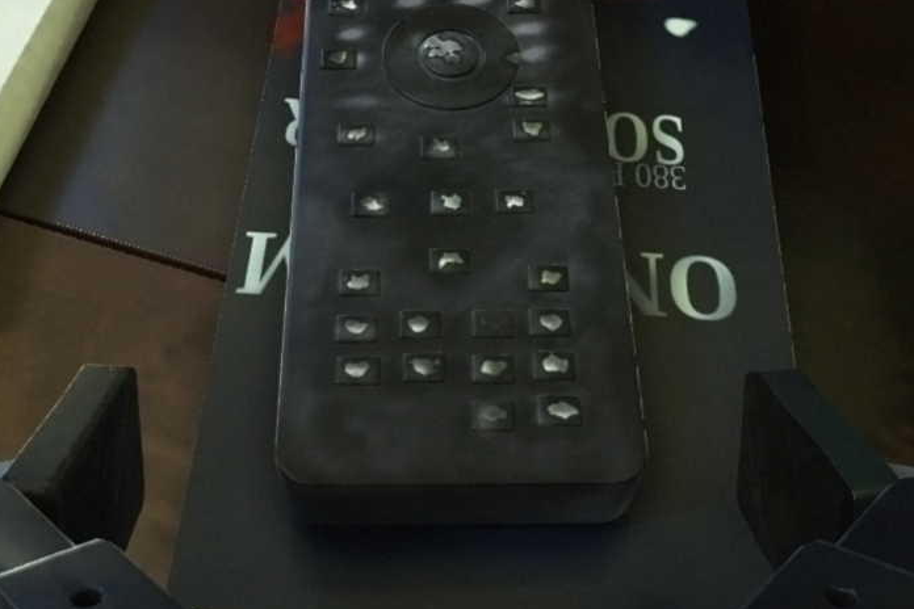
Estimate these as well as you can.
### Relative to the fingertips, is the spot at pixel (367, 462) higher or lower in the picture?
lower

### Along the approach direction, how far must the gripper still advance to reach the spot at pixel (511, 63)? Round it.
approximately 6 centimetres

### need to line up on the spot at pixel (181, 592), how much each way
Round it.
left 4 centimetres; down 4 centimetres

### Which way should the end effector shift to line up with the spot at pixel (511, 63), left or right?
right

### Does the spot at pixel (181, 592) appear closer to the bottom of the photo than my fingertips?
yes

